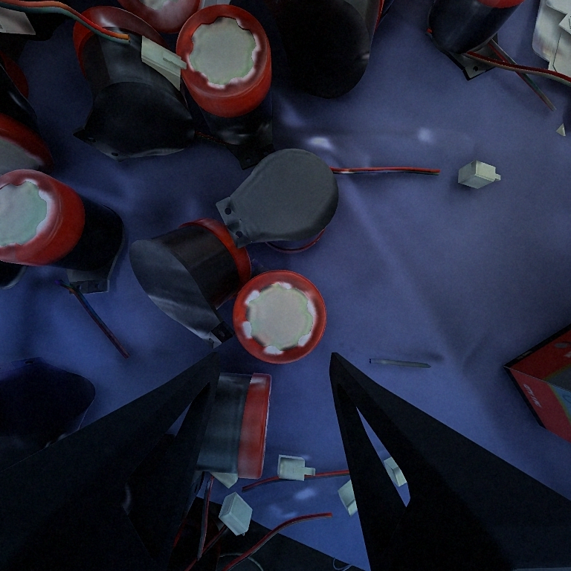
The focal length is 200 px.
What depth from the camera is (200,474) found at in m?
0.12

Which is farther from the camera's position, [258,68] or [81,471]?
[258,68]

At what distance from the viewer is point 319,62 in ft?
0.41

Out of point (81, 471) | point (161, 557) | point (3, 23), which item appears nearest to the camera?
point (81, 471)

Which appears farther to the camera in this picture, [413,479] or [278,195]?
[278,195]

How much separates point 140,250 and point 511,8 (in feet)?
0.85

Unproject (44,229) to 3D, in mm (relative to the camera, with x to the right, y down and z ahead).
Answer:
(-125, -29, 101)

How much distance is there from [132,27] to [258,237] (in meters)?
0.12

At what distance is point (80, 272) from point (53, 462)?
14.8 cm

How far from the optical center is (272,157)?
0.350ft

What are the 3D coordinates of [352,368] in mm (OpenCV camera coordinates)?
(28, 35, 82)

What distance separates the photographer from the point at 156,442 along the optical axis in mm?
54

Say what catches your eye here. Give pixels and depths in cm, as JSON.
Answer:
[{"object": "buzzer", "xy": [294, 323], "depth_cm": 10.6}]

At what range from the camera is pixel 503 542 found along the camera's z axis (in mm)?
27

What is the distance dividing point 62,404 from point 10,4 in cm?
20.0

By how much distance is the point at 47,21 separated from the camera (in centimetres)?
13.4

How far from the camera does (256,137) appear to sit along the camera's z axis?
141 millimetres

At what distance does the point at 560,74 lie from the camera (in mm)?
129
